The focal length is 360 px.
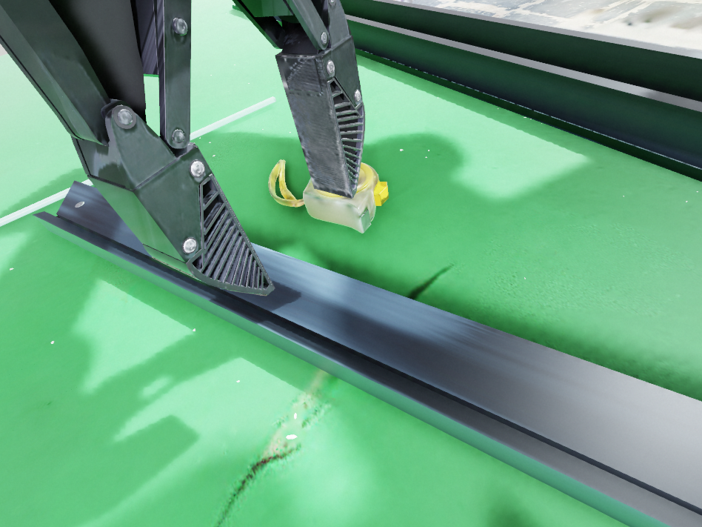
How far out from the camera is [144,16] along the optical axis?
0.313ft

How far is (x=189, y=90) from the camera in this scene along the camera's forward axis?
4.04 inches

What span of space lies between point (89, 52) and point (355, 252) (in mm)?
212

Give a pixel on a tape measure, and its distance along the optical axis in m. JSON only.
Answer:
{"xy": [340, 205], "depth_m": 0.290}

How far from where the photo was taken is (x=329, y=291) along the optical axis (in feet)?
0.741

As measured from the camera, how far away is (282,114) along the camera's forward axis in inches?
19.01

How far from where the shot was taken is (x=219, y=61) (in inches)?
27.31

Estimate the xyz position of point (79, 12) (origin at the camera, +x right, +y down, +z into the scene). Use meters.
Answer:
(-0.064, -0.059, 0.086)

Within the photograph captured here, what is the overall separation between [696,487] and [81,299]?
1.291 ft

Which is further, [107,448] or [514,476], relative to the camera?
[107,448]

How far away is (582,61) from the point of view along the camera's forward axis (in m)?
0.391

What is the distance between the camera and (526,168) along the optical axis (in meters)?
0.319

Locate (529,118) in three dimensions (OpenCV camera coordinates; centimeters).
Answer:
(18.3, -14.9, 37.4)

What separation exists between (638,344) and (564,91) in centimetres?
24.8

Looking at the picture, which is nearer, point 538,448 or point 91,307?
point 538,448

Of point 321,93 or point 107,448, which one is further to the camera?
point 107,448

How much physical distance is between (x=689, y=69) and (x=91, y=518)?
542 millimetres

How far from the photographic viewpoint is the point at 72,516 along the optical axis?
0.625 ft

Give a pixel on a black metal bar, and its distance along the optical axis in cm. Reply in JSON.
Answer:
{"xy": [531, 391], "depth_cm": 16.5}
